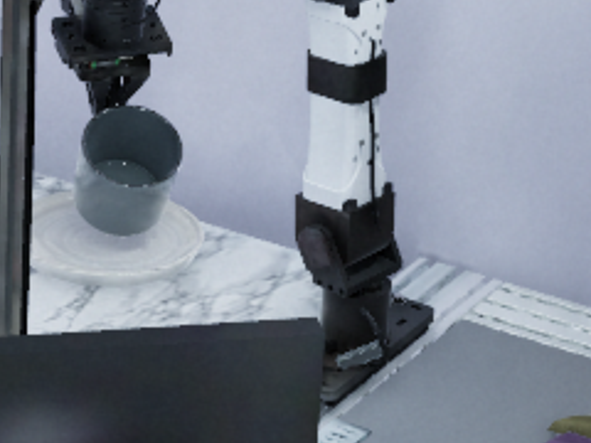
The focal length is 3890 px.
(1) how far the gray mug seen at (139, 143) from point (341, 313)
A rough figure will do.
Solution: 0.3 m.
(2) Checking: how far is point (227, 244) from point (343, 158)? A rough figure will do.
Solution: 0.3 m.
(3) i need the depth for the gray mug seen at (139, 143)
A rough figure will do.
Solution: 3.7 m.
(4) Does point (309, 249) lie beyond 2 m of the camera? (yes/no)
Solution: Yes.
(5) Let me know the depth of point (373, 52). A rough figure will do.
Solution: 3.4 m.
